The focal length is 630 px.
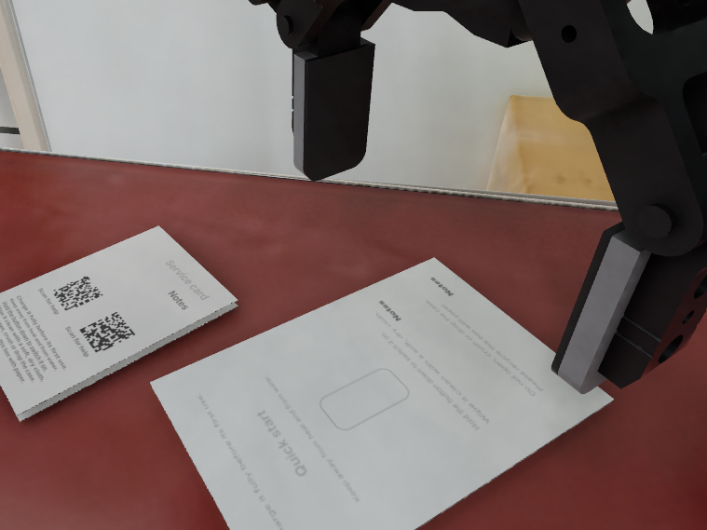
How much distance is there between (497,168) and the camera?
1299mm

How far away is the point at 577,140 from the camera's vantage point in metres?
1.195

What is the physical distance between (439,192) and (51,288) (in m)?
0.151

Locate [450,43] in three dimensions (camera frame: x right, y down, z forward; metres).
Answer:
(0.198, -0.463, 1.325)

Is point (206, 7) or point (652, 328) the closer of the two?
point (652, 328)

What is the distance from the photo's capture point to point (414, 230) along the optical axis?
0.778 feet

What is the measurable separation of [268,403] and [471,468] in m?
0.053

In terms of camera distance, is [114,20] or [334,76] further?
[114,20]

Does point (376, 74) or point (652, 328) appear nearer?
point (652, 328)

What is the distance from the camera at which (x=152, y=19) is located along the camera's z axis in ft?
4.367

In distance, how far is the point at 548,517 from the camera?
0.507 ft

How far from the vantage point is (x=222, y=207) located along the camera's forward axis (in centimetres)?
24.2

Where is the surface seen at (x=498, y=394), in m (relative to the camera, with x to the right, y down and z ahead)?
(0.039, 0.035, 0.178)

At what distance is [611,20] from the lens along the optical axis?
89mm

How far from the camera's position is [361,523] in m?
0.146

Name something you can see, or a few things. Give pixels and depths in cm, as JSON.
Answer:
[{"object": "white leaflet", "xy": [308, 443], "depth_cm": 16.1}, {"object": "small white card", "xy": [71, 316], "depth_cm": 18.5}]

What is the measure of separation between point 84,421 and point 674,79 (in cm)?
15.2

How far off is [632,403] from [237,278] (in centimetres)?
12.2
